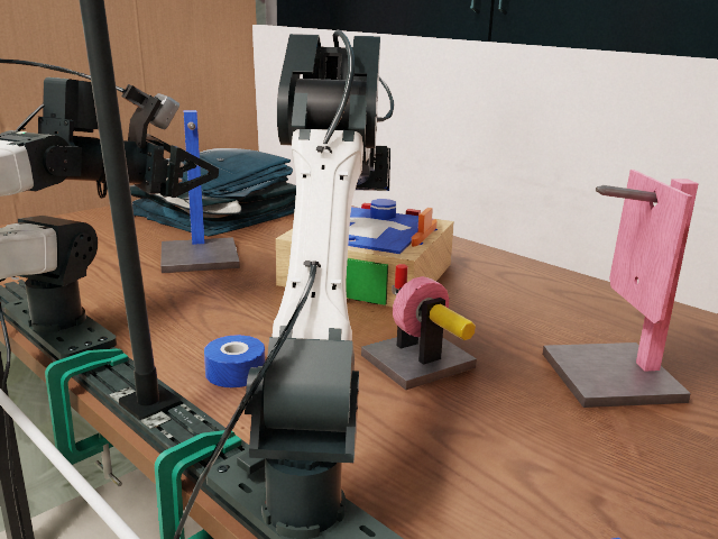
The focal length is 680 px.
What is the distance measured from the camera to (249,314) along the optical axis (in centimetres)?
99.8

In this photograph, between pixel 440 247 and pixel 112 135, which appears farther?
pixel 440 247

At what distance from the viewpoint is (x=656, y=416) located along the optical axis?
0.774m

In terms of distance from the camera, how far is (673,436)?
0.738m

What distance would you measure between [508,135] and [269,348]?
0.830 meters

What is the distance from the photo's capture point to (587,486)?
2.149ft

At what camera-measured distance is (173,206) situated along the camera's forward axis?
1.388 m

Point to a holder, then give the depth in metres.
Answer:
[413,364], 0.842 metres

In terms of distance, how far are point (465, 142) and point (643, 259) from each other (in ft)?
1.883

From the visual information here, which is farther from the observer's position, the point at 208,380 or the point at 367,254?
the point at 367,254

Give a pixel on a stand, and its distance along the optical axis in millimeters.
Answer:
[226,250], 1210 millimeters

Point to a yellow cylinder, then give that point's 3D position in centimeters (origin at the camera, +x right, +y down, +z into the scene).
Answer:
(463, 327), at (11.9, 6.5, 77.1)

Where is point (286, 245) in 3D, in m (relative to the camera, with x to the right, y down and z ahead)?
(-0.114, -0.038, 1.071)

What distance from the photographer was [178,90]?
1565 millimetres

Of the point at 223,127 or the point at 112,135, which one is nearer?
the point at 112,135

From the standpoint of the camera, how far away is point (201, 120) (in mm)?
1624

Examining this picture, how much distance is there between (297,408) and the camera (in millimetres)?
524

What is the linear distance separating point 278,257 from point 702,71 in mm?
683

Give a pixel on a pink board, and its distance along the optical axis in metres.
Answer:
[638, 254], 0.800 metres

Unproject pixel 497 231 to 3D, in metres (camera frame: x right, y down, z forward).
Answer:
(0.263, -0.071, 1.296)

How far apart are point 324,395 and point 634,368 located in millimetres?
490
